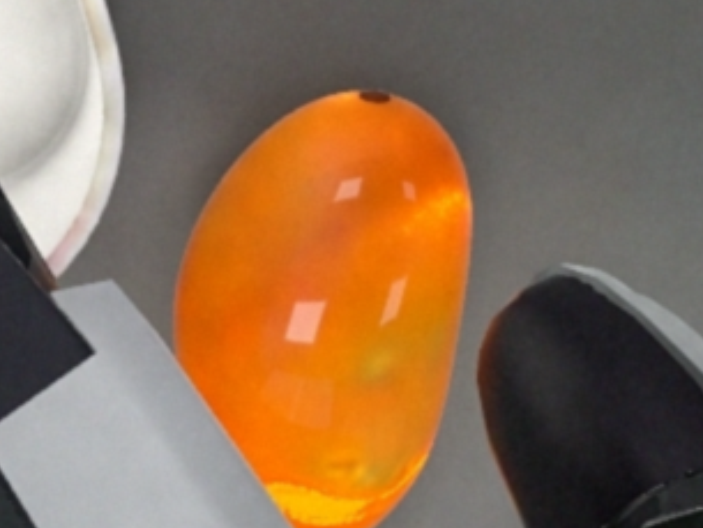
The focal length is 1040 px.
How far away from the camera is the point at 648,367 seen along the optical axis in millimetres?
118

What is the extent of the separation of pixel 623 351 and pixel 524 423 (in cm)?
1.4

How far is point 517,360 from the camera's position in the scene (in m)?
0.128

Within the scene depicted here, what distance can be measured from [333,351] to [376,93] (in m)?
0.057

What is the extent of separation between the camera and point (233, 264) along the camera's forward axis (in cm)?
21.5

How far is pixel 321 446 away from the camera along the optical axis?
22.6 cm

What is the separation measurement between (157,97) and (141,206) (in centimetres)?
2.8

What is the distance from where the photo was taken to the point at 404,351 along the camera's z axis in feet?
0.724

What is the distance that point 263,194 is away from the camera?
0.706 feet

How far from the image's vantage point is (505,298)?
0.930ft

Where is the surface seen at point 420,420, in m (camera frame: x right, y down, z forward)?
(0.015, 0.035, 0.236)

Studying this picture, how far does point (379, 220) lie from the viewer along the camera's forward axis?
0.212 meters

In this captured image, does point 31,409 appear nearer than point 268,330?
Yes

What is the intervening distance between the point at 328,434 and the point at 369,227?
1.84 inches

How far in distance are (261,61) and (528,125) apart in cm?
7.2

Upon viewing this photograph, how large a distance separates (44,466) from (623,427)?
0.085 m

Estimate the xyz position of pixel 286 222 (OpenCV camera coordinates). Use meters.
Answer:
(-0.013, -0.009, 0.212)

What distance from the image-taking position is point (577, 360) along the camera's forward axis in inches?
4.75

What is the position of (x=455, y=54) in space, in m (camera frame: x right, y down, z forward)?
(0.026, -0.053, 0.263)

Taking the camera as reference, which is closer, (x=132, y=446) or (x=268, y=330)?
(x=132, y=446)
